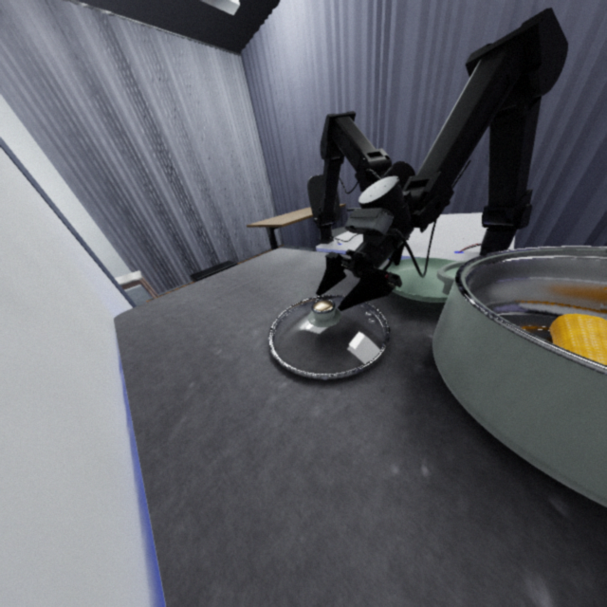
Distance from the clear glass lid at pixel (347, 339) to the surface at (331, 266) in inches? Answer: Roughly 5.9 in.
Distance from the surface at (317, 258) to the surface at (255, 403) in inches? Answer: Roughly 23.5 in.
Distance from the surface at (158, 579) to the surface at (196, 312) in inches? Answer: Roughly 18.0 in.
Distance from the surface at (472, 388) to the surface at (429, 571) in inches? Answer: Roughly 5.6 in.
The clear glass lid at pixel (347, 339) is how far from the camera in inches? Answer: Roughly 11.8 in.
